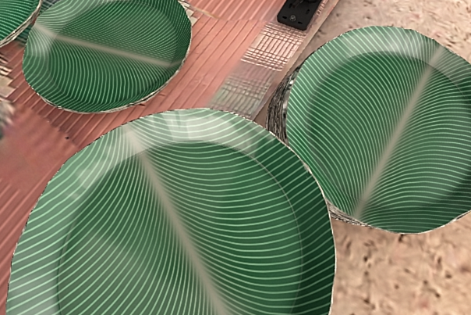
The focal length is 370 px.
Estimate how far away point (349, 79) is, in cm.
60.1
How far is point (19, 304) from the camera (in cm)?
35.1
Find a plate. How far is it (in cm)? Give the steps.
Location: (69, 62)
Edges: (29, 85), (184, 8)
Size in the image = √((184 - 29)² + (85 - 8)²) = 173 px
Real size ≈ 32.3 cm
Distance = focal length × real size / size in the image = 370 × 32.3 / 173 = 69.1 cm
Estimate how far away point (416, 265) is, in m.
0.57
